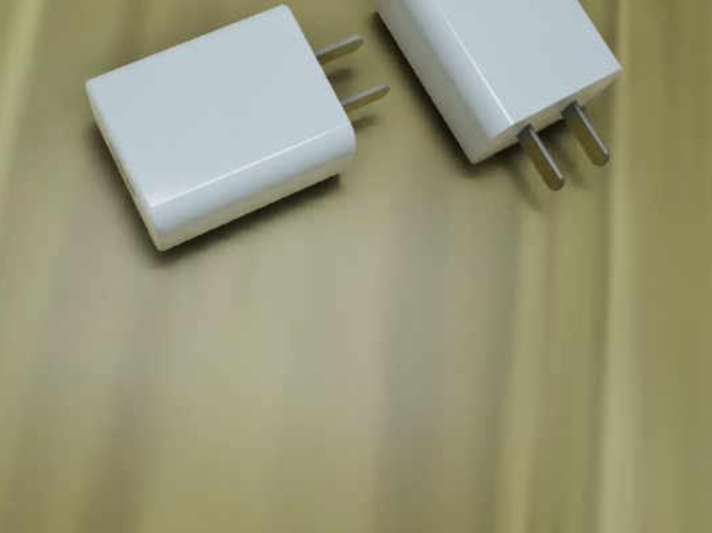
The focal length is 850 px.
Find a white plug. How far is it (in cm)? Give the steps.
Pixel: (251, 79)
Edges: (118, 168), (325, 77)
Span in the image = sqrt((325 - 118)^2 + (168 - 77)^2) = 226 px
Actual span: about 4.7 cm
Distance from the camera = focal length * actual span / span in the image = 850 * 4.7 / 226 = 17.7 cm
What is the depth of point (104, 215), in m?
0.187
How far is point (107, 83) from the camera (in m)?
0.170
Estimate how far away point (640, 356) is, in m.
0.195
